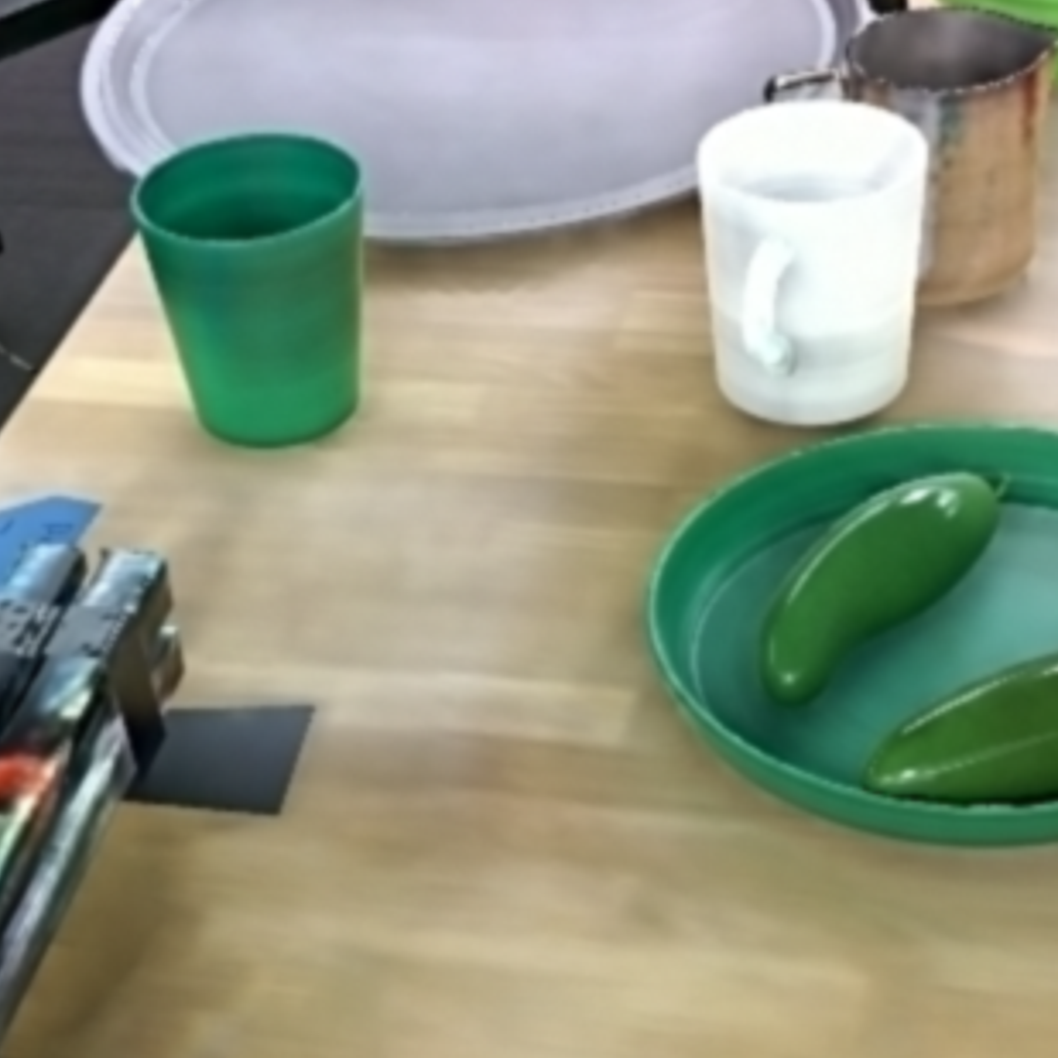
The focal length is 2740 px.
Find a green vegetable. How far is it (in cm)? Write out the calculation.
Position in the image: (830, 600)
Opposite edges: (838, 524), (913, 619)
Apparent size = √((913 − 838)² + (619 − 524)²) = 121 px
Real size ≈ 3.6 cm
Distance = focal length × real size ÷ apparent size = 2740 × 3.6 ÷ 121 = 81.5 cm
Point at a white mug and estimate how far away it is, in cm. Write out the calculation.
Position in the image: (840, 234)
Opposite edges: (813, 100), (813, 423)
Apparent size = 423 − 100 = 323 px
Real size ≈ 10.6 cm
Distance = focal length × real size ÷ apparent size = 2740 × 10.6 ÷ 323 = 89.9 cm
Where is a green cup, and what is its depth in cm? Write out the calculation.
Position in the image: (272, 272)
Opposite edges: (246, 134), (246, 448)
Apparent size = 448 − 134 = 314 px
Real size ≈ 10.4 cm
Distance = focal length × real size ÷ apparent size = 2740 × 10.4 ÷ 314 = 90.8 cm
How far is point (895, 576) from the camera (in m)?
0.790
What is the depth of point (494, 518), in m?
0.874
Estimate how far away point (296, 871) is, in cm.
74.9
